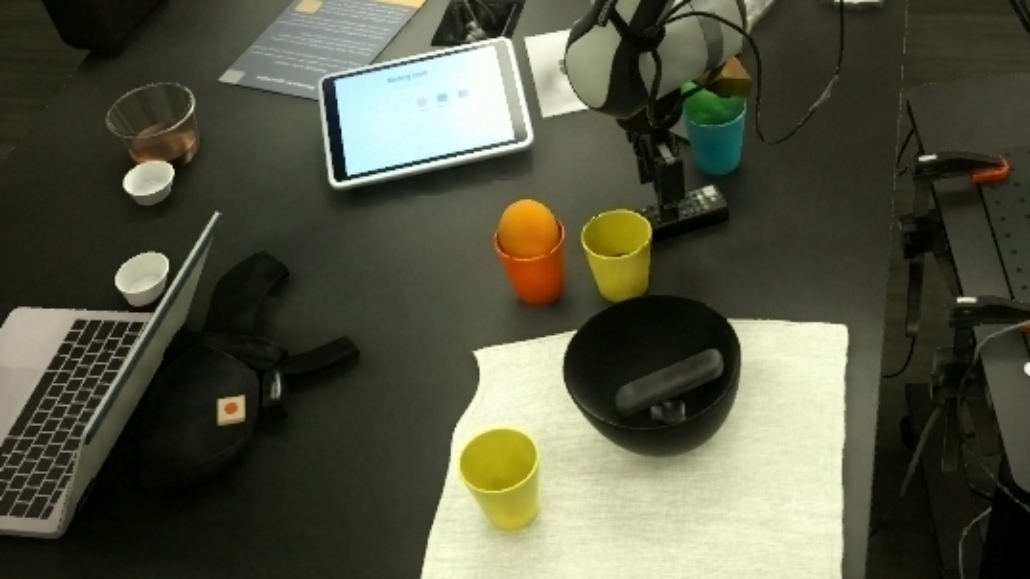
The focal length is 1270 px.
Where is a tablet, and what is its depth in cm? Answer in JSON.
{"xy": [421, 119], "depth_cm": 162.9}
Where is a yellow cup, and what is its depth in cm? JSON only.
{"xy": [488, 455], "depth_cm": 123.4}
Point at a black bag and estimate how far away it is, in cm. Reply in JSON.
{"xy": [179, 415], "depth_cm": 134.7}
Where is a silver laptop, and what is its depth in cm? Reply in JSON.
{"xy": [81, 407], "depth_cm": 140.3}
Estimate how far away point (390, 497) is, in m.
1.28
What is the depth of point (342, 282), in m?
1.51
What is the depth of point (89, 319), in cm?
150.1
